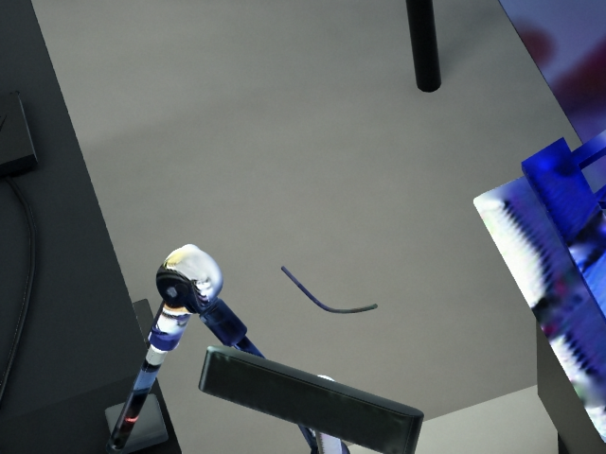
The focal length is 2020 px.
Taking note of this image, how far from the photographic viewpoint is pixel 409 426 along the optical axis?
1453 millimetres

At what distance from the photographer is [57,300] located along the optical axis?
197.9 cm

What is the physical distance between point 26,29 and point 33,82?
0.237ft

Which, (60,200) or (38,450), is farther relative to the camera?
(60,200)

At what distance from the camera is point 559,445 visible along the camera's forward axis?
8.346ft

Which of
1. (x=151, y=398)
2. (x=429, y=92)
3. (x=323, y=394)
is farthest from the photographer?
(x=429, y=92)

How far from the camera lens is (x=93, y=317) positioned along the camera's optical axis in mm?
1964

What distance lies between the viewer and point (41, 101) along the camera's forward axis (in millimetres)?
2111

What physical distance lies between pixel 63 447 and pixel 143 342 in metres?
0.129

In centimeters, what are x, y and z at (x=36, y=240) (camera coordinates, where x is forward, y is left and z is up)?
(201.3, 26.6, -1.4)

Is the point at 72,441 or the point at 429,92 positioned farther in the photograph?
the point at 429,92

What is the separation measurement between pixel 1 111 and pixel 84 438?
0.378m

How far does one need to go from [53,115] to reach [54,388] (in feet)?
1.051

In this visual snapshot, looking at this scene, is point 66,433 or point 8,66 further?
point 8,66

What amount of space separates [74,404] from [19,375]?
66mm

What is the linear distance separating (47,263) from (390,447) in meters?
0.644

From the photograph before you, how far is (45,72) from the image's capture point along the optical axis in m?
2.130

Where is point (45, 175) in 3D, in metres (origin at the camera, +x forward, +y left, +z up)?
(2.060, 0.262, 0.053)

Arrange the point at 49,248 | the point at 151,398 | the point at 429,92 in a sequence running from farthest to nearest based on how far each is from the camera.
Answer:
1. the point at 429,92
2. the point at 49,248
3. the point at 151,398

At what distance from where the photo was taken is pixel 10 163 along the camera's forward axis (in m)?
2.039

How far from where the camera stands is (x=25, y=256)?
6.597ft

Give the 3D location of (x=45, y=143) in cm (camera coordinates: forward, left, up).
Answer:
(208.1, 26.5, 8.6)

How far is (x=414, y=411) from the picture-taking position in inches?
57.66
